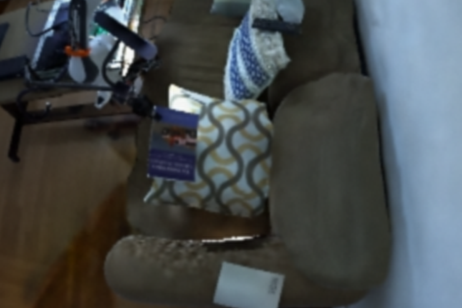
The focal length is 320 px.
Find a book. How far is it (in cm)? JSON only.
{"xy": [181, 144], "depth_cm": 101.8}
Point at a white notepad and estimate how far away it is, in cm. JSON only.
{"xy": [235, 292], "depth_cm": 85.7}
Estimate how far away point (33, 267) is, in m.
1.45
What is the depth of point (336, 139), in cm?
93.0
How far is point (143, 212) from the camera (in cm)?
117.5
